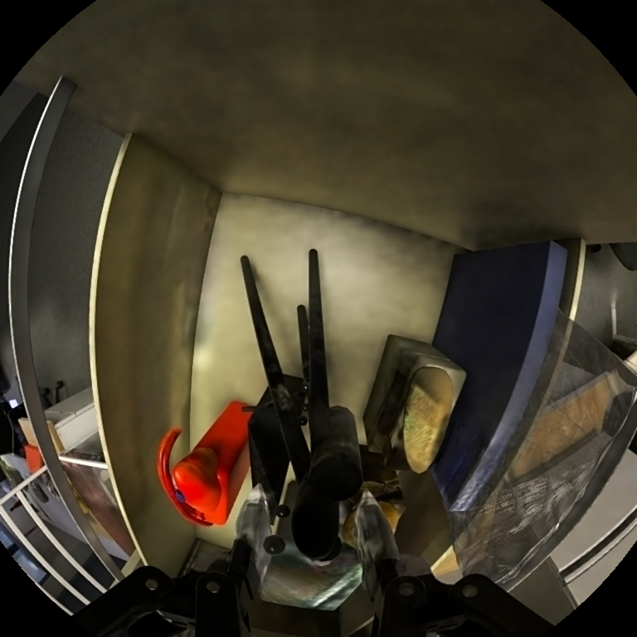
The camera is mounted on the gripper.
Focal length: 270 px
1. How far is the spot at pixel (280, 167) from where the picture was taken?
180 mm
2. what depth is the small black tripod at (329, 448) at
101 mm
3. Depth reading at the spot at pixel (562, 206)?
97 mm
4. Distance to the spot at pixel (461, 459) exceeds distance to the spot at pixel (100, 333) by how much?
25 mm
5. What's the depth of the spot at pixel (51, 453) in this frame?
88 mm
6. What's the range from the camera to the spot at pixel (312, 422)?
119 mm
